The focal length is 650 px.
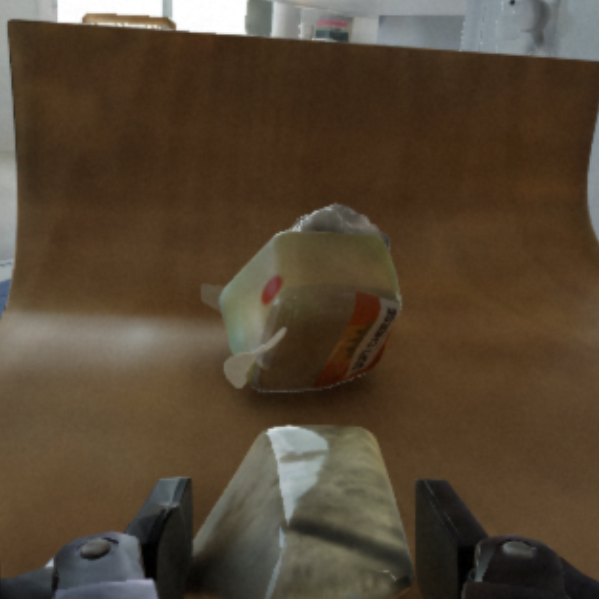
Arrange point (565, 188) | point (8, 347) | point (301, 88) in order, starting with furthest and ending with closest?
1. point (565, 188)
2. point (301, 88)
3. point (8, 347)

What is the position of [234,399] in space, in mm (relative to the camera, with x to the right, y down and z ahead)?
(-23, 33, 233)

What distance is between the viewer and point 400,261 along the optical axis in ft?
1.224

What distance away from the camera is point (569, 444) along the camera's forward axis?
0.748 ft

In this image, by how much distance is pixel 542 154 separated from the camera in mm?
404

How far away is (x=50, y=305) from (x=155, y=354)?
7.1 cm

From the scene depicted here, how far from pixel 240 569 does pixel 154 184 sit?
0.851 feet

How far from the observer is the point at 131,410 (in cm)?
21.7

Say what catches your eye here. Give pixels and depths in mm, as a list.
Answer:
- opened food packet (328, 335): 220 mm
- pale faceted chunk (255, 559): 118 mm

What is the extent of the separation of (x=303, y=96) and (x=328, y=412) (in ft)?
0.640

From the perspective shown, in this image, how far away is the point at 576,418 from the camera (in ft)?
0.800

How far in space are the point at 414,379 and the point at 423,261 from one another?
13.1 centimetres

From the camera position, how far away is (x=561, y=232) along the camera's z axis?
0.408 m

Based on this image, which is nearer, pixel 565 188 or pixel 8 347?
pixel 8 347

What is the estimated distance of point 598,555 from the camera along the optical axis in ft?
0.582

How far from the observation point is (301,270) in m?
0.214

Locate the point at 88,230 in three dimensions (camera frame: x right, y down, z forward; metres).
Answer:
(-0.110, -0.038, 0.332)
